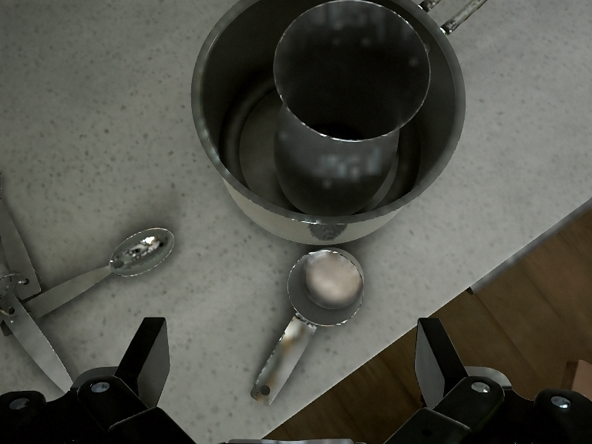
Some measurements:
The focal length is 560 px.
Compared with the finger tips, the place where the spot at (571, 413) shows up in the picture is lower.
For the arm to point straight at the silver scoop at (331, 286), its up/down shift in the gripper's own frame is 7.7 cm down.
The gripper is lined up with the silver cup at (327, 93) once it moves 2.4 cm right and 5.9 cm up.
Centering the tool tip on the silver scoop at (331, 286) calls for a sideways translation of 2.7 cm right.
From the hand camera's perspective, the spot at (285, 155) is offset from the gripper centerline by 2.8 cm up.
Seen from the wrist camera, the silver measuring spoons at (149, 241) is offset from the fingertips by 11.0 cm left.
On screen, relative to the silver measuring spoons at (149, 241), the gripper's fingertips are lower.
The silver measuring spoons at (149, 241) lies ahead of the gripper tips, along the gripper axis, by 21.5 cm.
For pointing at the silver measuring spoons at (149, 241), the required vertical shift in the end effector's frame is down.
